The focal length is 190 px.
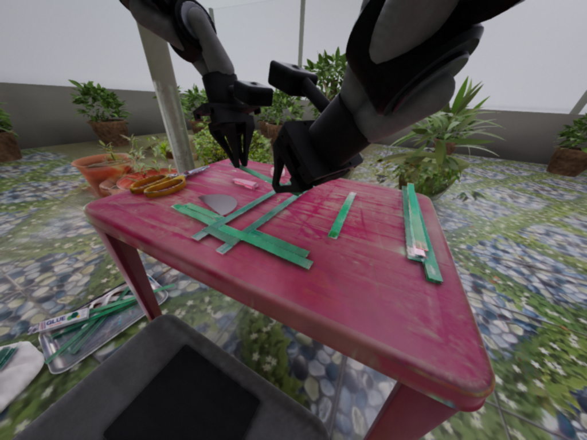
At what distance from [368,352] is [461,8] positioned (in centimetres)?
23.2

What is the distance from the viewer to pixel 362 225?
329 mm

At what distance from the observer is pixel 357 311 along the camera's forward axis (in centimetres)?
19.2

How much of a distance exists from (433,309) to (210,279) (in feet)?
0.846

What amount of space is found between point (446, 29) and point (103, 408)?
62.3 centimetres

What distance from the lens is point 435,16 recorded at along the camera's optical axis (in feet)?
0.264

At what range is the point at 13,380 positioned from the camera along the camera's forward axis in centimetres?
46.9

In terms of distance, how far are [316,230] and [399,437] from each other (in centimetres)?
27.3

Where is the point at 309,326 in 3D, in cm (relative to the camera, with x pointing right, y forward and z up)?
(1.7, 19.0, -11.0)

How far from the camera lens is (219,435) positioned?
0.297 meters

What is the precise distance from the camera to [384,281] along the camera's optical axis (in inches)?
8.92

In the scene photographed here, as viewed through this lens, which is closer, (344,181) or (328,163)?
(328,163)

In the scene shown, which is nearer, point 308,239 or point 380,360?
point 380,360

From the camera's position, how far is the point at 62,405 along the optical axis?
0.322m

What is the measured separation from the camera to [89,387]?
34.3cm

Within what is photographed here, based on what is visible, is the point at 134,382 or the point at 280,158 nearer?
the point at 280,158

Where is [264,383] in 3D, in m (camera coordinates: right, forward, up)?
(-0.057, 0.369, -0.325)
